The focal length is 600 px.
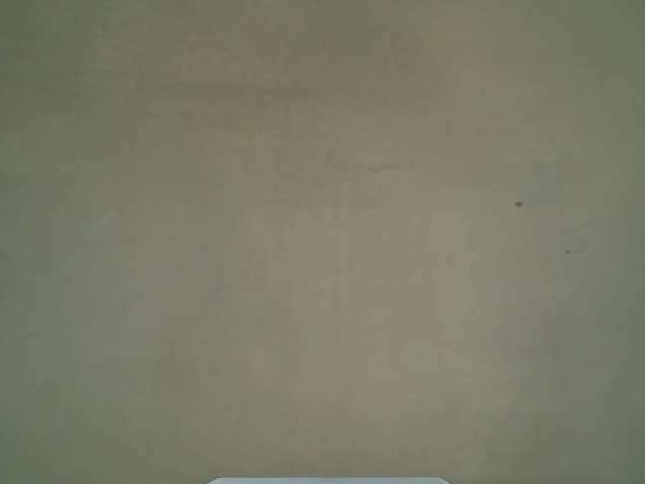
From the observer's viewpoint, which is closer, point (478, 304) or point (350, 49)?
point (478, 304)

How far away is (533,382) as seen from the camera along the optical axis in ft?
0.939

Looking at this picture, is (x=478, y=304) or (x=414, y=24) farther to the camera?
(x=414, y=24)

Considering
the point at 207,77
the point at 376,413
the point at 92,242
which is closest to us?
the point at 376,413

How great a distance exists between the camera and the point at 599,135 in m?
0.317

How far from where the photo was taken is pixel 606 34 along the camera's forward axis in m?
0.332

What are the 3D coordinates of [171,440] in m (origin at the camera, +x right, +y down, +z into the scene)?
(-0.071, 0.093, 0.283)

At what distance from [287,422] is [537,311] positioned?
0.439 ft

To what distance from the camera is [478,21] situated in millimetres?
335

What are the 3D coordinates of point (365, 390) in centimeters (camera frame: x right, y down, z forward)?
(2.1, 7.1, 28.7)

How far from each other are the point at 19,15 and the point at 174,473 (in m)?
0.264

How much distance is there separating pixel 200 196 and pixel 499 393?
0.585 ft

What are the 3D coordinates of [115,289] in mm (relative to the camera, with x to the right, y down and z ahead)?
(-103, 24, 301)

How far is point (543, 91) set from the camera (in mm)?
324

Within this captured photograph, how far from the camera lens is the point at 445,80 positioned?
0.326 m

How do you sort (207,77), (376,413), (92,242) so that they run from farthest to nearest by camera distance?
1. (207,77)
2. (92,242)
3. (376,413)

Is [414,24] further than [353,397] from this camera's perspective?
Yes

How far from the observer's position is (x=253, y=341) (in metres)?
0.294

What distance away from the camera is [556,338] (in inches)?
11.47

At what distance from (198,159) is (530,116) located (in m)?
0.179

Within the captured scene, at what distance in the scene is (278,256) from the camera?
30.3 centimetres
